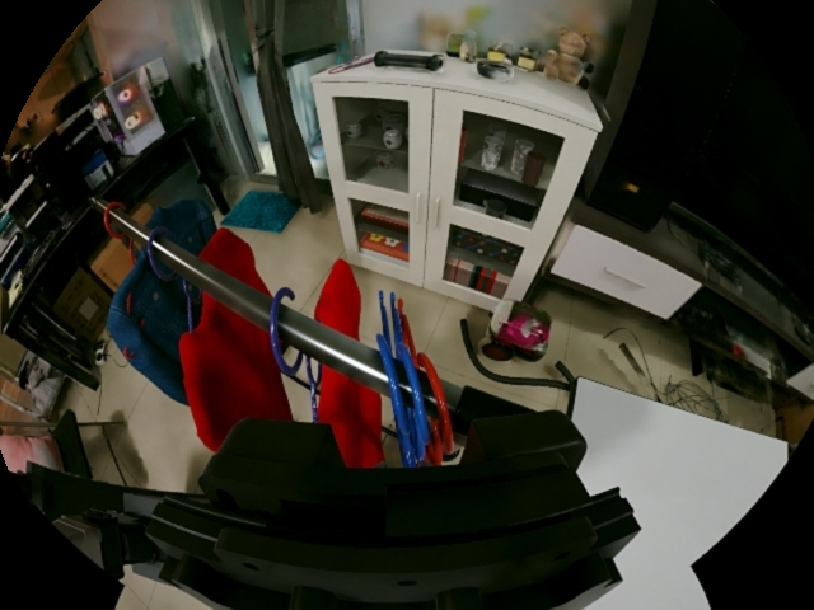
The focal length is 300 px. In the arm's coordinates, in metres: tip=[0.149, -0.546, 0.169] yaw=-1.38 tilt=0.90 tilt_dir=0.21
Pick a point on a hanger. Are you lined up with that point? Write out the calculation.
Hanger: pixel (402, 425)
Going straight down, the gripper lands at: (405, 471)
Gap right in the picture ≈ 0.000 m
Gap up in the picture ≈ 0.023 m
Picture right, in the arm's axes = (cos(yaw), sin(yaw)) = (cos(-1.38), sin(-1.38)) = (0.190, -0.982)
Picture up, in the arm's axes = (-sin(yaw), cos(yaw)) = (0.982, 0.190)
Move = gap right · picture right + gap up · picture up = 0.000 · (0.190, -0.982) + 0.023 · (0.982, 0.190) = (0.023, 0.004) m
Goal = tip + move = (0.149, -0.546) + (0.023, 0.004) = (0.172, -0.542) m
Distance to move = √(0.023² + 0.004²) = 0.023 m
Lined up (within 0.02 m)? 0.023 ≥ 0.02, so no
